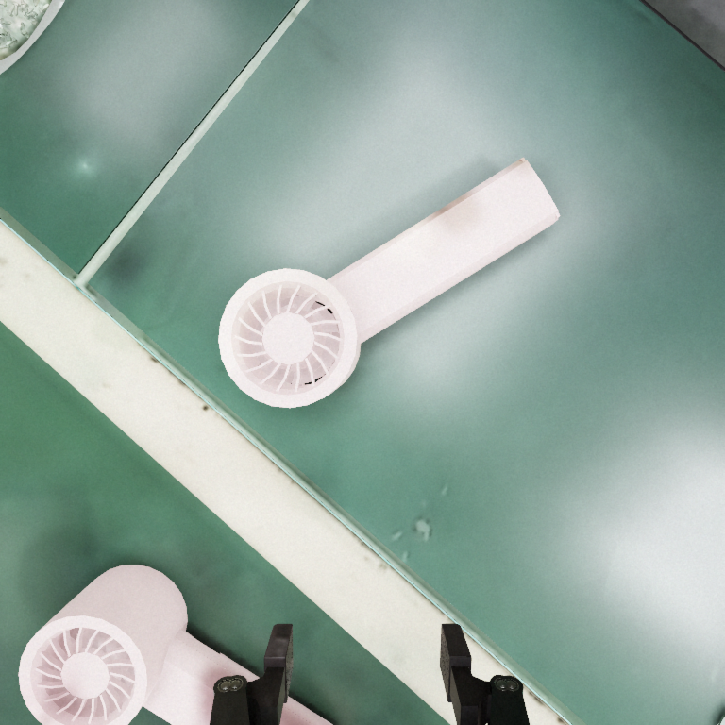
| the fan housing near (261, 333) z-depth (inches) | 8.1 |
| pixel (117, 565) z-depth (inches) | 10.5 |
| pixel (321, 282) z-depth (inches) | 8.0 |
